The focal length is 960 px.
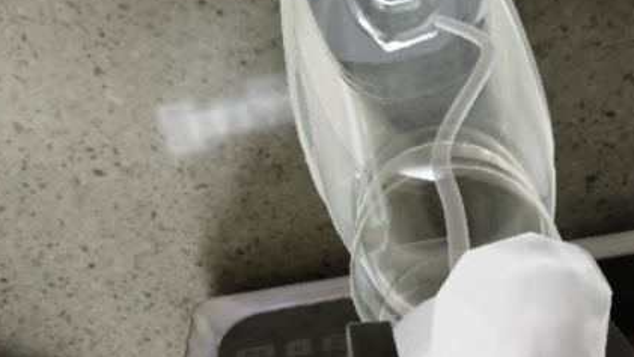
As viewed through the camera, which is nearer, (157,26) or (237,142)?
(157,26)

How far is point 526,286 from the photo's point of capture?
0.122 meters

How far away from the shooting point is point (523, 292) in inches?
4.78

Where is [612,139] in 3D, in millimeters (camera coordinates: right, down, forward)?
(137, -18, 440)

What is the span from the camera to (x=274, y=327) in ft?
1.379

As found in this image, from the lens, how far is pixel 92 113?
43.5 cm

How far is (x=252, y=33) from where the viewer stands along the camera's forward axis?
1.359 feet

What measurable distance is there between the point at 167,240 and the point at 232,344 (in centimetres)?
7.8

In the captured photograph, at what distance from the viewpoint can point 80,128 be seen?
43.9 centimetres

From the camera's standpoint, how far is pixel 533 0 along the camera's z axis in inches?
15.96

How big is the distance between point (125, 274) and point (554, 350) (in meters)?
0.387

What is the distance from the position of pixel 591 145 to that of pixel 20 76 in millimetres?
260

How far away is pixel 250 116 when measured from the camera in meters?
0.435

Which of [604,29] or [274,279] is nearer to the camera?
[604,29]

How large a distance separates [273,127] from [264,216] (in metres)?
0.049

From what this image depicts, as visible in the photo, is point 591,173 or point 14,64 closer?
point 14,64

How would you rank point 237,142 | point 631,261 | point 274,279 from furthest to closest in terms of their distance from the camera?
point 274,279, point 237,142, point 631,261

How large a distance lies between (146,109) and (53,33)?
51 mm

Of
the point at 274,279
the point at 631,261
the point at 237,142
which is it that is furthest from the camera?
the point at 274,279

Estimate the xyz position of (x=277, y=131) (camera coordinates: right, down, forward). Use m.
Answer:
(-0.018, -0.021, 0.439)

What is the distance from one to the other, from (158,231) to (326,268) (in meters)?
0.085

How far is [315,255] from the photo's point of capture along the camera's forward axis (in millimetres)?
476

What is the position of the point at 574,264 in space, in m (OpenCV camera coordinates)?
(0.034, 0.011, 0.126)
